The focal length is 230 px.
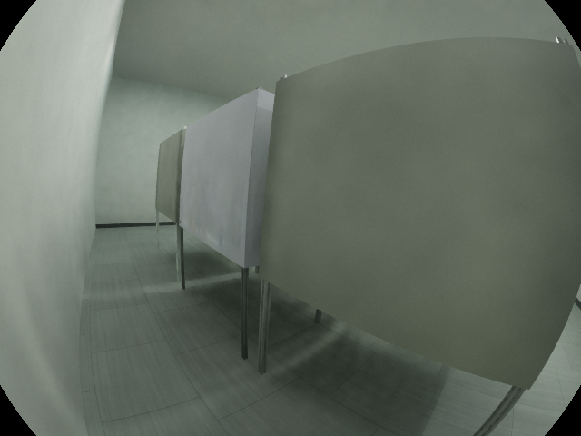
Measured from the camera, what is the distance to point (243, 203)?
121.3 centimetres

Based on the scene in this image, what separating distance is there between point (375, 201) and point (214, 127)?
1283mm

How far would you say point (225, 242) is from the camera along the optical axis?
138.3cm

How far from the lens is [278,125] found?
100.5 cm

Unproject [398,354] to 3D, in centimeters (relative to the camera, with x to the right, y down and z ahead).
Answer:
(82.7, 105.1, 142.7)

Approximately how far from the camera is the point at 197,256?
3.293 metres

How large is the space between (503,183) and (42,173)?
1802 mm

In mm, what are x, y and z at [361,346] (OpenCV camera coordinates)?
(559, 1008, 1560)

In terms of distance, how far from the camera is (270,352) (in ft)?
4.745

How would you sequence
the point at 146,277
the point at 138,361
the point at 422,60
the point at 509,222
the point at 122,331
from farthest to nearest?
the point at 146,277 > the point at 122,331 > the point at 138,361 > the point at 422,60 > the point at 509,222

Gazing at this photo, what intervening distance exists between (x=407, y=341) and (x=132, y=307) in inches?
83.86

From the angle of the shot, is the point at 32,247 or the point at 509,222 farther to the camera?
the point at 32,247

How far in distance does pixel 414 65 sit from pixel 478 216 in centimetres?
48.9

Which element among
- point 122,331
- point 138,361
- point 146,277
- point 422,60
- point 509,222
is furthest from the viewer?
point 146,277

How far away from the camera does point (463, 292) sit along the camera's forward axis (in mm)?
481

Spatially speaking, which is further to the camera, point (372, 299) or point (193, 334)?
point (193, 334)

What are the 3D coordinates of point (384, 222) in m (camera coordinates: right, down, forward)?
(0.286, 0.012, 0.664)

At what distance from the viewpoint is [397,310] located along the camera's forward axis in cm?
62.7

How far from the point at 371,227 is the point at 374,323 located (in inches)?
12.82

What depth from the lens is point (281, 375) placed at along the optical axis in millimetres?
1226

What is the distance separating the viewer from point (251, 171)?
1.170m

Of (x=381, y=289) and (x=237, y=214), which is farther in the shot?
(x=237, y=214)

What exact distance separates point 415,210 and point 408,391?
4.160ft
